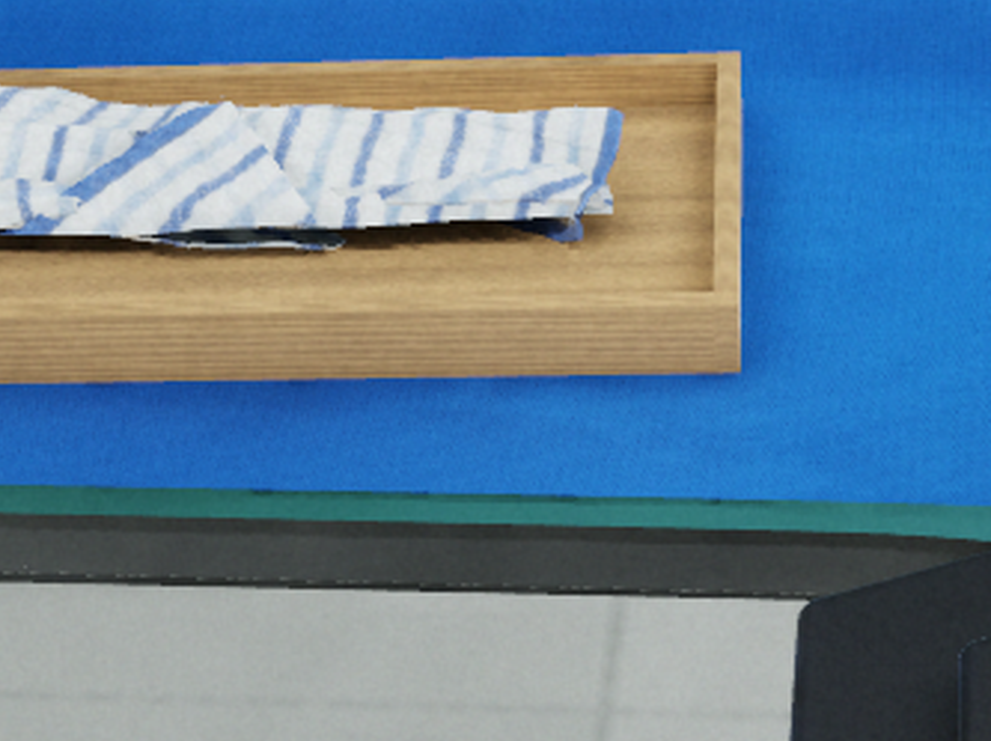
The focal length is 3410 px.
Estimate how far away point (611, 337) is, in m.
1.07
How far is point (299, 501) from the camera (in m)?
1.03
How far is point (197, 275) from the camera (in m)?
1.13
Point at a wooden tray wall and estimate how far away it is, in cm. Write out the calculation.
Position in the image: (671, 325)
Endpoints: (160, 300), (161, 380)
Span in the image = √((161 − 160)² + (380 − 300)²) = 80 px
Physical span ≈ 2.7 cm
Distance from the camera = focal length × physical span ÷ span in the image = 3410 × 2.7 ÷ 80 = 115.1 cm
